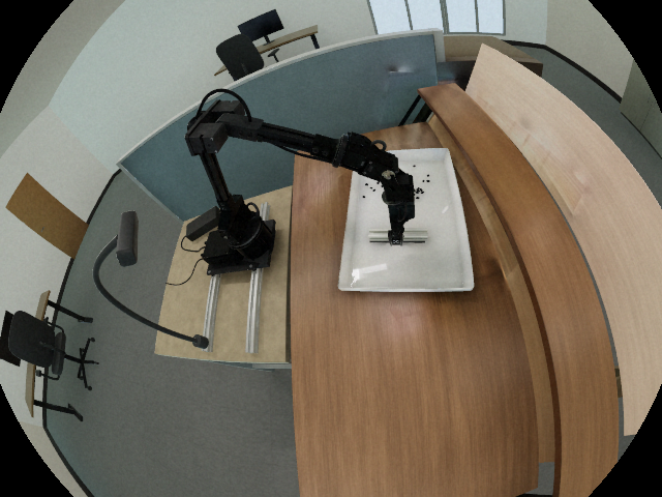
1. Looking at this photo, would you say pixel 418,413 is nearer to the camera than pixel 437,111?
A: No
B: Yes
B
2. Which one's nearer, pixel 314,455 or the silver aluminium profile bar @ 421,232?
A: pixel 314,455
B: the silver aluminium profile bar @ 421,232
A
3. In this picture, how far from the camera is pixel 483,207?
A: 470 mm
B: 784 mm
A
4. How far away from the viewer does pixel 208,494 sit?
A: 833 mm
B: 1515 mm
A
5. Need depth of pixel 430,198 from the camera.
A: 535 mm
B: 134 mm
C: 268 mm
A
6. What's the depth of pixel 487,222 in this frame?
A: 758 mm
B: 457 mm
B
